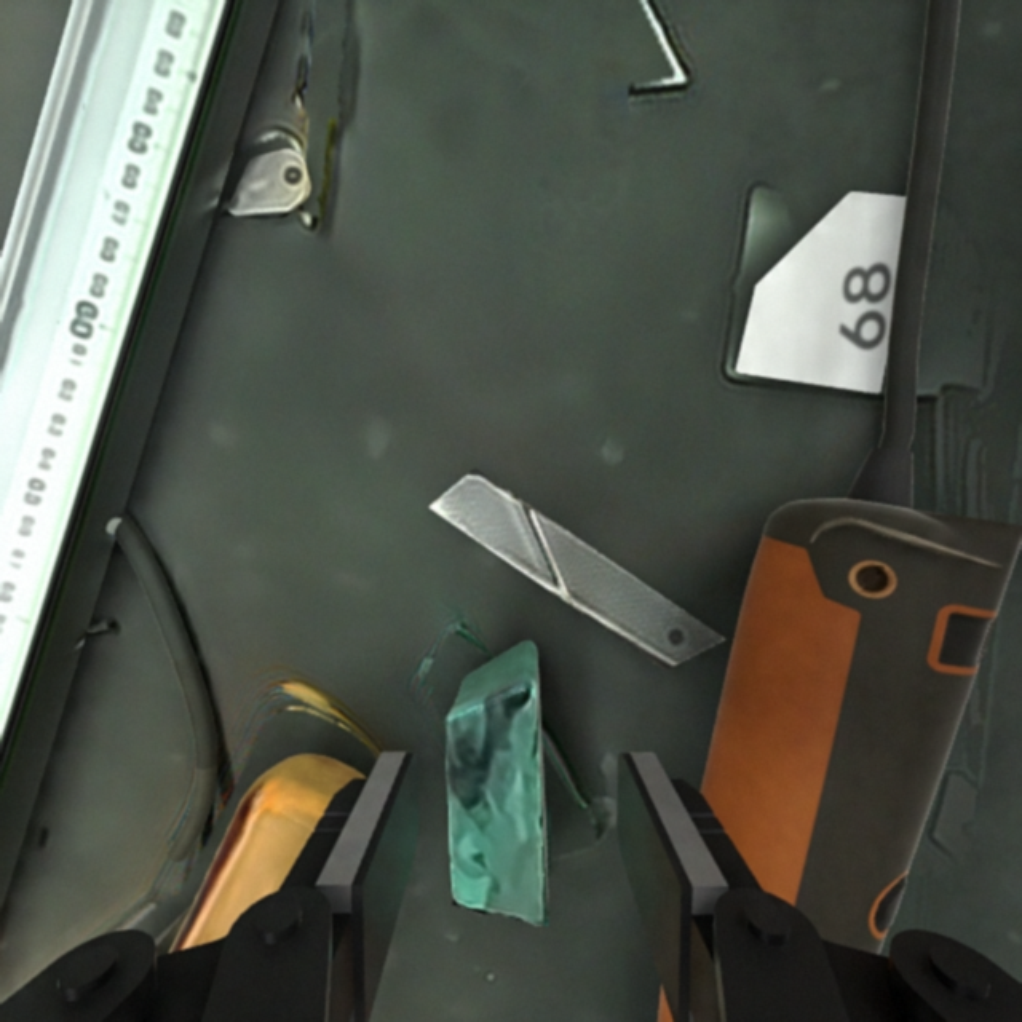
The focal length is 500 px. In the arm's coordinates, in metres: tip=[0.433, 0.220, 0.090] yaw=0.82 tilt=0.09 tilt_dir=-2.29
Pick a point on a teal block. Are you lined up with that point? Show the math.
Teal block: pixel (479, 842)
Spot straight below the gripper: (524, 755)
Gap right in the image ≈ -0.011 m
Gap up in the image ≈ -0.023 m
Image right, in the arm's axes = (cos(yaw), sin(yaw)) = (cos(0.82), sin(0.82)) = (0.682, 0.731)
Image up, in the arm's axes = (-sin(yaw), cos(yaw)) = (-0.731, 0.682)
Move = gap right · image right + gap up · image up = -0.011 · (0.682, 0.731) + (-0.023) · (-0.731, 0.682) = (0.009, -0.024) m
New position = tip + move = (0.433, 0.220) + (0.009, -0.024) = (0.442, 0.196) m
Distance to move = √(0.009² + (-0.024)²) = 0.026 m
Lined up (within 0.02 m)? 0.026 ≥ 0.02, so no
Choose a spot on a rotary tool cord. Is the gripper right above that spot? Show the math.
Rotary tool cord: pixel (917, 233)
Spot straight below the gripper: (524, 755)
Gap right in the image ≈ 0.088 m
Gap up in the image ≈ 0.123 m
Image right, in the arm's axes = (cos(yaw), sin(yaw)) = (cos(0.82), sin(0.82)) = (0.682, 0.731)
Image up, in the arm's axes = (-sin(yaw), cos(yaw)) = (-0.731, 0.682)
Move = gap right · image right + gap up · image up = 0.088 · (0.682, 0.731) + 0.123 · (-0.731, 0.682) = (-0.030, 0.148) m
New position = tip + move = (0.433, 0.220) + (-0.030, 0.148) = (0.403, 0.368) m
Distance to move = √((-0.030)² + 0.148²) = 0.151 m
Lined up (within 0.02 m)? 0.151 ≥ 0.02, so no
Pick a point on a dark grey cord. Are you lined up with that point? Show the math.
Dark grey cord: pixel (203, 732)
Spot straight below the gripper: (524, 755)
Gap right in the image ≈ -0.103 m
Gap up in the image ≈ -0.013 m (as if seen from straight overhead; perspective puts the point's pixel above the landing spot)
Image right, in the arm's axes = (cos(yaw), sin(yaw)) = (cos(0.82), sin(0.82)) = (0.682, 0.731)
Image up, in the arm's axes = (-sin(yaw), cos(yaw)) = (-0.731, 0.682)
Move = gap right · image right + gap up · image up = -0.103 · (0.682, 0.731) + (-0.013) · (-0.731, 0.682) = (-0.061, -0.084) m
New position = tip + move = (0.433, 0.220) + (-0.061, -0.084) = (0.372, 0.136) m
Distance to move = √((-0.061)² + (-0.084)²) = 0.104 m
Lined up (within 0.02 m)? 0.104 ≥ 0.02, so no
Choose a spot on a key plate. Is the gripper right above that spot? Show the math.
Key plate: pixel (285, 186)
Spot straight below the gripper: (524, 755)
Gap right in the image ≈ -0.073 m
Gap up in the image ≈ 0.155 m
Image right, in the arm's axes = (cos(yaw), sin(yaw)) = (cos(0.82), sin(0.82)) = (0.682, 0.731)
Image up, in the arm's axes = (-sin(yaw), cos(yaw)) = (-0.731, 0.682)
Move = gap right · image right + gap up · image up = -0.073 · (0.682, 0.731) + 0.155 · (-0.731, 0.682) = (-0.163, 0.052) m
New position = tip + move = (0.433, 0.220) + (-0.163, 0.052) = (0.270, 0.272) m
Distance to move = √((-0.163)² + 0.052²) = 0.171 m
Lined up (within 0.02 m)? 0.171 ≥ 0.02, so no
